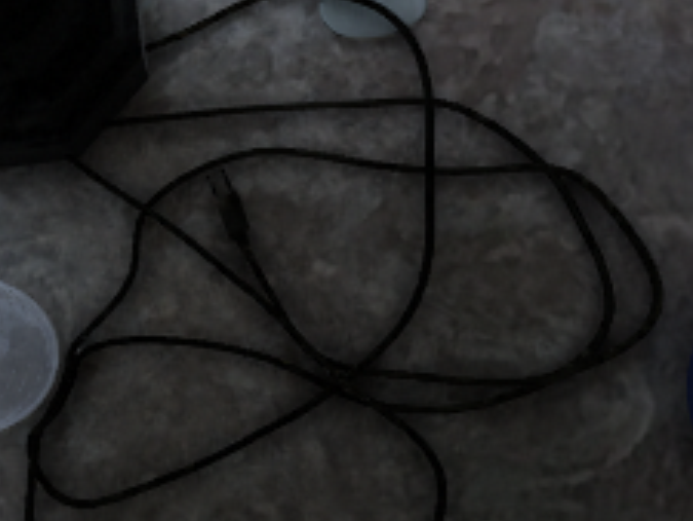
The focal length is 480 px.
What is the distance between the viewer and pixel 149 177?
210mm

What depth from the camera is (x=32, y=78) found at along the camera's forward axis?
18.0 cm

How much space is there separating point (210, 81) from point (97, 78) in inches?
2.13

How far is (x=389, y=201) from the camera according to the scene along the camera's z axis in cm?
23.0

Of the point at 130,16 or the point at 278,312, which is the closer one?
the point at 278,312

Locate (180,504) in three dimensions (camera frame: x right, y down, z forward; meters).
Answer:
(-0.070, 0.099, 0.174)

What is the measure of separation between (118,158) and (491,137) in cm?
17.0

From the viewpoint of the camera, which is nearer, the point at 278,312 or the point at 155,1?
the point at 278,312

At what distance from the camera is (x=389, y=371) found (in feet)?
0.67

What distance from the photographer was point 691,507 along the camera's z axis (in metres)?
0.22

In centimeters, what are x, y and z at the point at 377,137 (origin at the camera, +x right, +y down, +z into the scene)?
(0.5, -5.5, 23.7)

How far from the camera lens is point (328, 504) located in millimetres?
188

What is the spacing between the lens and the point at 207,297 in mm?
200

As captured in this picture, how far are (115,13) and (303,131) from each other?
0.10m

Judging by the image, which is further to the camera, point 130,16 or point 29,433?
point 130,16

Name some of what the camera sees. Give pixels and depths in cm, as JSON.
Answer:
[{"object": "black cable", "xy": [586, 362], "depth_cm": 22.1}, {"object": "lamp", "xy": [10, 4], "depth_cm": 16.7}]

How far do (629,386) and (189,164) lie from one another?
0.20m

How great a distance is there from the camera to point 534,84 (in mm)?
259
